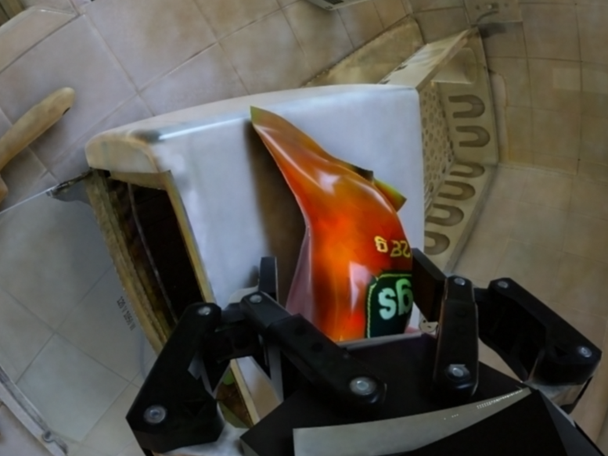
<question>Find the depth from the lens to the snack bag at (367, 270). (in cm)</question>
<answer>around 14.6 centimetres</answer>
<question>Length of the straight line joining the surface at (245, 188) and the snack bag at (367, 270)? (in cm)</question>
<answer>around 6.7 centimetres</answer>
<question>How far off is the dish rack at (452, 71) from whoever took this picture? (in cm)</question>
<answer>around 52.6 centimetres</answer>
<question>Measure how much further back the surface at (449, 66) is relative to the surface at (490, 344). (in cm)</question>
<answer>around 40.5 centimetres</answer>
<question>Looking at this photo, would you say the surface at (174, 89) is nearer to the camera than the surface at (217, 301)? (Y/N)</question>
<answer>N</answer>
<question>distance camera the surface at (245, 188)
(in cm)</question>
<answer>around 15.1 centimetres</answer>
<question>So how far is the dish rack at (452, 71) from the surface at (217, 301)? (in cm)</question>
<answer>around 58.4 centimetres</answer>
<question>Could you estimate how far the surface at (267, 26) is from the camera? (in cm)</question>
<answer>around 36.4 centimetres</answer>
